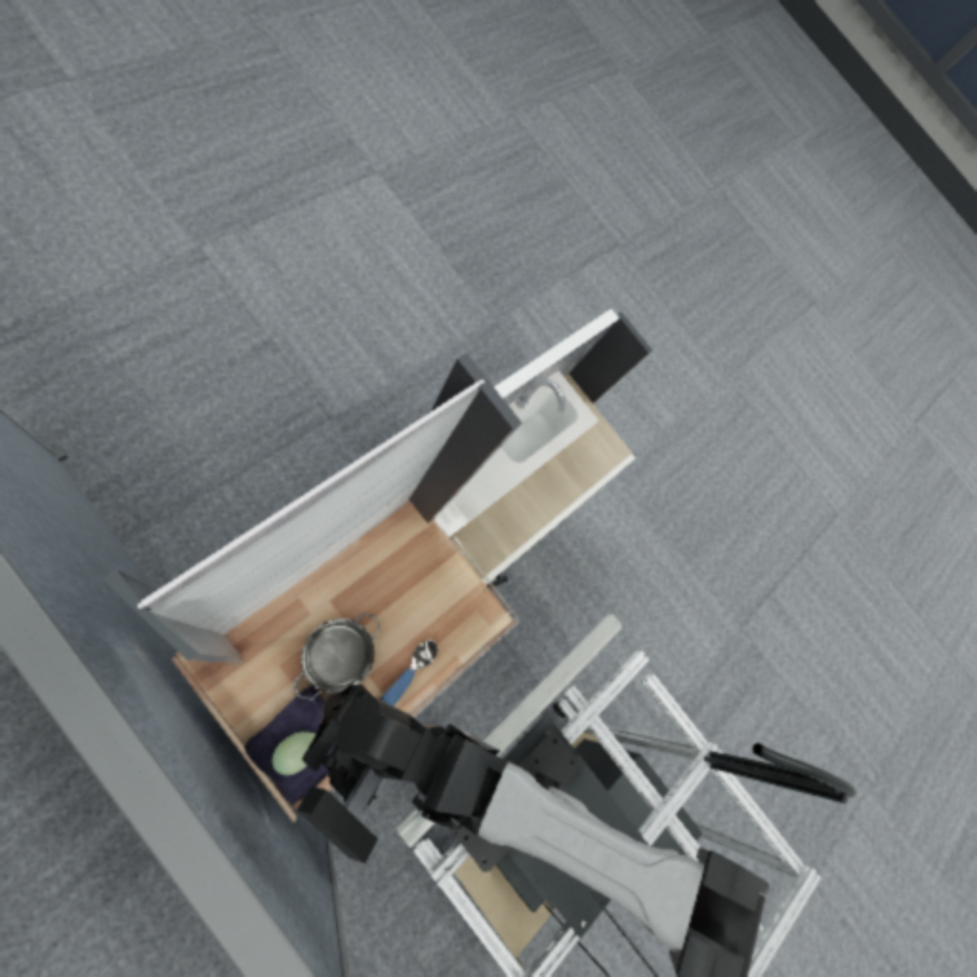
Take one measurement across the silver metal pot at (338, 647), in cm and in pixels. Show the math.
Physical span ≈ 9.9 cm
Edges: (303, 648), (371, 665)
Span in the image = sqrt((371 - 303)^2 + (665 - 648)^2) = 70 px
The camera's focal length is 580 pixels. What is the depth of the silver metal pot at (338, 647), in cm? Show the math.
Distance from the camera = focal length * physical span / span in the image = 580 * 9.9 / 70 = 82.0 cm
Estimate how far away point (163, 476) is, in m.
1.388
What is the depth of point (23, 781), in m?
1.157
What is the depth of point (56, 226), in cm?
147.8
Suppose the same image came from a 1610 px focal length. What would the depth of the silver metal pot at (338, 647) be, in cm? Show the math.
Distance from the camera = focal length * physical span / span in the image = 1610 * 9.9 / 70 = 227.7 cm
